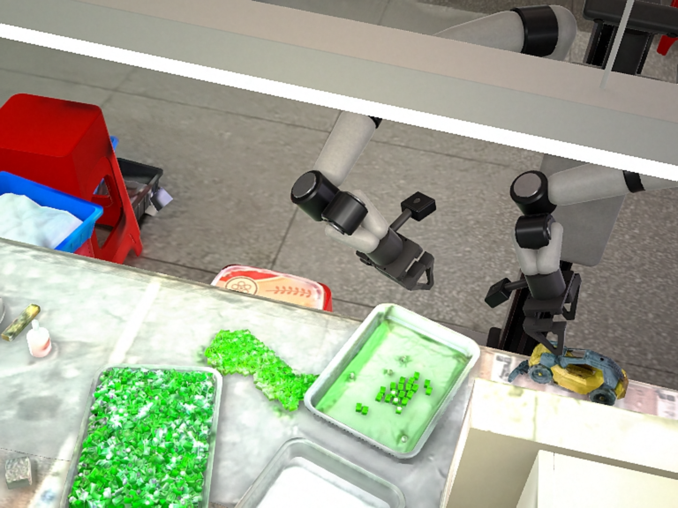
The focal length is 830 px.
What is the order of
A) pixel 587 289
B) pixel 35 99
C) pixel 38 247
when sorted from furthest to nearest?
pixel 587 289 → pixel 35 99 → pixel 38 247

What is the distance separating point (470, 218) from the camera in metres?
3.009

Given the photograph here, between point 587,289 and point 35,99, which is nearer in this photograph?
point 35,99

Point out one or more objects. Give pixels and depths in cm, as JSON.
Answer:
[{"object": "metal tray", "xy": [354, 380], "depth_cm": 143.9}, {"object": "small white bottle", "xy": [41, 344], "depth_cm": 140.2}, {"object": "small grey block", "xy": [15, 470], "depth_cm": 123.7}]

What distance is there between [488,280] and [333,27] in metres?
2.222

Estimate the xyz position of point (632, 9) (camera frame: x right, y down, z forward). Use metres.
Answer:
(0.483, -0.403, 1.373)

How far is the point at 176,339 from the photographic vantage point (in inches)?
58.17

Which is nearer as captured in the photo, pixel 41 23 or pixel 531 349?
pixel 41 23

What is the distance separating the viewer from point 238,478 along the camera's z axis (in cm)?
127.7

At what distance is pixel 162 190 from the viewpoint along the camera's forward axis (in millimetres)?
2817

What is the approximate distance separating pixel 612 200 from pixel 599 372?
36.2 centimetres

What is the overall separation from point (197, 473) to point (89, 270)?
0.522 meters

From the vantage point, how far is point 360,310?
2.613 meters

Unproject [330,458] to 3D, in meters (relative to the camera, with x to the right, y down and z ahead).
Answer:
(-0.013, 0.317, 1.292)

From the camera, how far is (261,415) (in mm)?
1369

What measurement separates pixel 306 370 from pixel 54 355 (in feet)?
1.421

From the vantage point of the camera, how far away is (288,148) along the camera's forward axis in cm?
325.1

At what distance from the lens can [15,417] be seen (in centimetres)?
132.8
